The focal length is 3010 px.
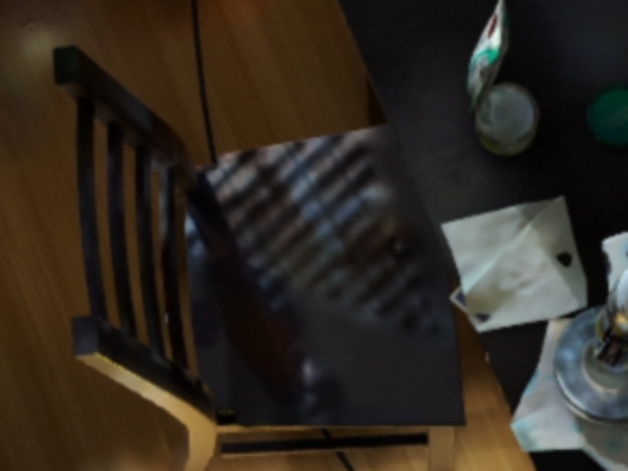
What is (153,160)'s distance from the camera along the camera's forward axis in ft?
13.883

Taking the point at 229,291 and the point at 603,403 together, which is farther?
the point at 229,291

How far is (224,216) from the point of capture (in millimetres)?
4397

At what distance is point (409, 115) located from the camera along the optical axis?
4.126m

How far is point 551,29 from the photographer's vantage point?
414.9 centimetres

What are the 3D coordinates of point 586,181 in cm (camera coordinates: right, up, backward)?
(37.0, 7.3, -409.3)

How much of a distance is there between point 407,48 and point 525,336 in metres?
0.437

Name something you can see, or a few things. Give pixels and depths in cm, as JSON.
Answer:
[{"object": "chair", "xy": [338, 338], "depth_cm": 434.9}, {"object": "green round lid", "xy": [626, 117], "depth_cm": 410.7}, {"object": "white napkin", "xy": [517, 276], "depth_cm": 405.6}]

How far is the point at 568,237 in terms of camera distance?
160.22 inches

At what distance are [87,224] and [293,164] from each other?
611 millimetres

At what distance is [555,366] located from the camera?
3980mm

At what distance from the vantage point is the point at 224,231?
4.391 metres

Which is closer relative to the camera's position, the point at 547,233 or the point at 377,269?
the point at 547,233

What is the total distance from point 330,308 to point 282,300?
0.070 metres

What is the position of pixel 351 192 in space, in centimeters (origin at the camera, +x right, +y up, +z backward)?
(5.5, 6.3, -440.0)

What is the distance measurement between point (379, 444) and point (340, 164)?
0.454 metres

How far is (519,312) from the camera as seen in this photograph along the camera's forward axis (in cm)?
404.5
